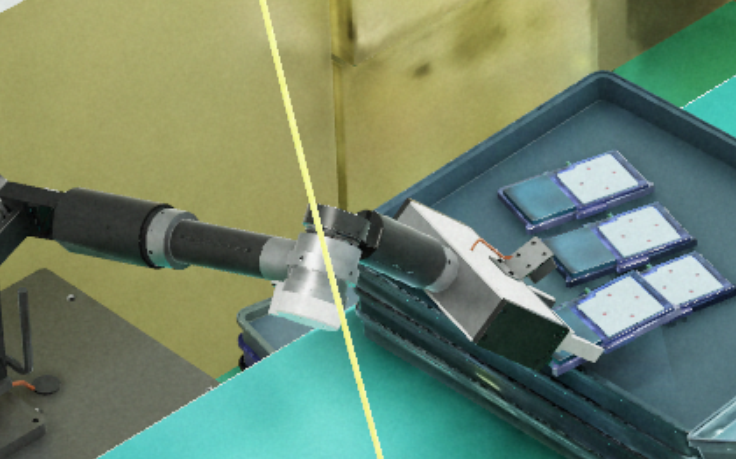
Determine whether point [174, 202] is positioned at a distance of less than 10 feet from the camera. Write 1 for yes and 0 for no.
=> 0
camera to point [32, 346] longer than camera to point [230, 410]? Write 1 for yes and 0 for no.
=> 1
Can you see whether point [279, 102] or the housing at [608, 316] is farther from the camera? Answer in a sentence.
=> In this photo, of point [279, 102] and the housing at [608, 316], the more distant one is point [279, 102].
